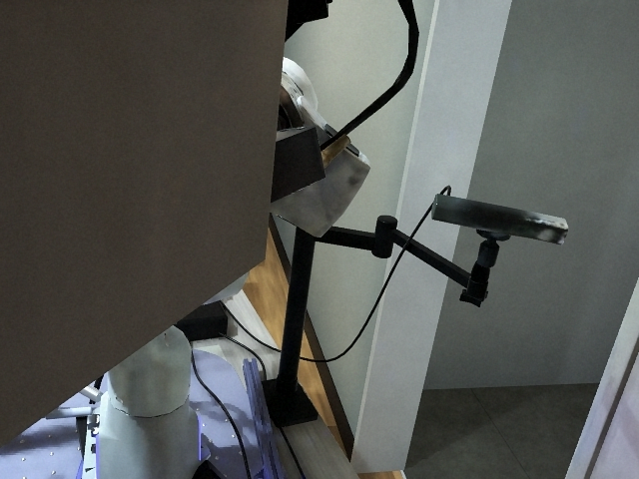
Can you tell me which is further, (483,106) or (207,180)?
(483,106)

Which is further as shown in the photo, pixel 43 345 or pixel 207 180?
pixel 207 180

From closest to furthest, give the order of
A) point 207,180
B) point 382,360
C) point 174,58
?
1. point 174,58
2. point 207,180
3. point 382,360

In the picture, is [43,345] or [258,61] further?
[258,61]

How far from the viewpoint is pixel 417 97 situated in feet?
5.45

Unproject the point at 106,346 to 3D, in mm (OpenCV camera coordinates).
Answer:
(-66, 33, 201)

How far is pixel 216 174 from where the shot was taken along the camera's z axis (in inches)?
9.14

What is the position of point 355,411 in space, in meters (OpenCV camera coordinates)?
(0.120, 0.567, 2.155)

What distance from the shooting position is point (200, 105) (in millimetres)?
212

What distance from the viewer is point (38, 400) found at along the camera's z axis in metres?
0.18

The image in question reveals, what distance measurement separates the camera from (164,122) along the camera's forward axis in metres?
0.20

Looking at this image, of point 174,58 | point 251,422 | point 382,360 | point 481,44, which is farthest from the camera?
point 382,360

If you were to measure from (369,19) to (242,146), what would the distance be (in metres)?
1.97

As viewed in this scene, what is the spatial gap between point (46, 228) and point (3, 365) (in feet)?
0.12

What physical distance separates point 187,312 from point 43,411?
6.8cm

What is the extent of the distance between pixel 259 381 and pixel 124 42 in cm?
107.5

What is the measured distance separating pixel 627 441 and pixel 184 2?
93.6 cm

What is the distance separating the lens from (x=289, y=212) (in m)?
0.44

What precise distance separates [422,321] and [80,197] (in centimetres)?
182.7

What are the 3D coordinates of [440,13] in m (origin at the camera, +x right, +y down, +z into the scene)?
(0.289, -0.538, 1.556)

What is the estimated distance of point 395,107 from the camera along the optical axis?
6.049 feet

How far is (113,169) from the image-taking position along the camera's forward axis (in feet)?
0.60

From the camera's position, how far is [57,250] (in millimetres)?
171
